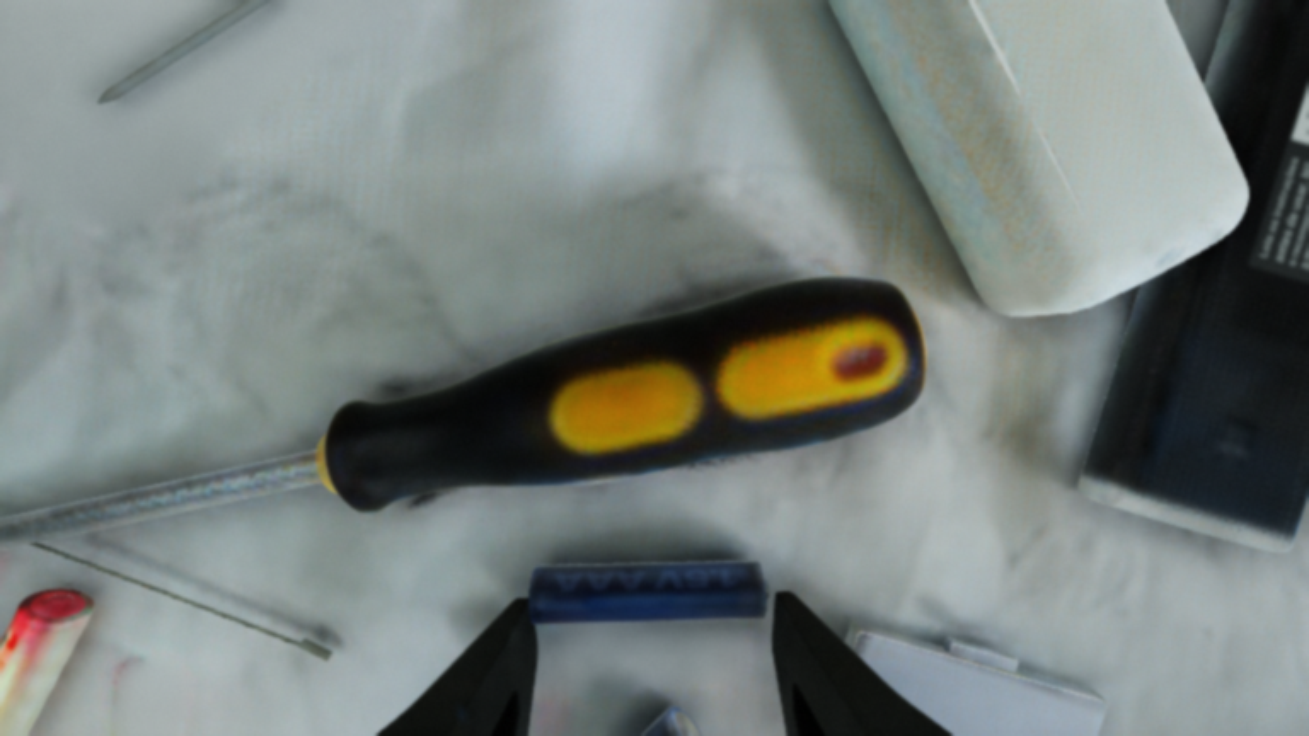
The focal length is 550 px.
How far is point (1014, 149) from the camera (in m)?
0.08
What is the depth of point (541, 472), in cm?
8.7
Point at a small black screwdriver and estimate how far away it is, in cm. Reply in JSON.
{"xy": [176, 53], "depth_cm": 10.1}
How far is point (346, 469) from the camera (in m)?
0.09
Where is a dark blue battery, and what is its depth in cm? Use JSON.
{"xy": [559, 583], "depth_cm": 9.9}
